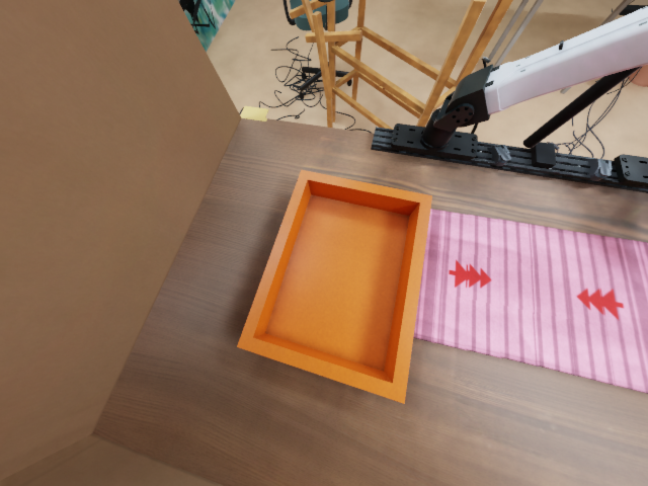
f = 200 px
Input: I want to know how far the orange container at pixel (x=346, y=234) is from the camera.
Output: Estimated at 46.5 cm.
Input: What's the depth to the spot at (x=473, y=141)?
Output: I'd estimate 48.9 cm.
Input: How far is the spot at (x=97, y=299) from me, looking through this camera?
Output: 34.4 cm from the camera.
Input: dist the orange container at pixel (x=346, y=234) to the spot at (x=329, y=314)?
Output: It comes to 17.9 cm.
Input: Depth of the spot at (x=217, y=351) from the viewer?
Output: It's roughly 40.8 cm from the lens.
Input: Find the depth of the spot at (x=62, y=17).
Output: About 25.1 cm.
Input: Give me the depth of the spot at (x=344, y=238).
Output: Around 46.2 cm.
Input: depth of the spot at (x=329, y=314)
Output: Roughly 41.4 cm.
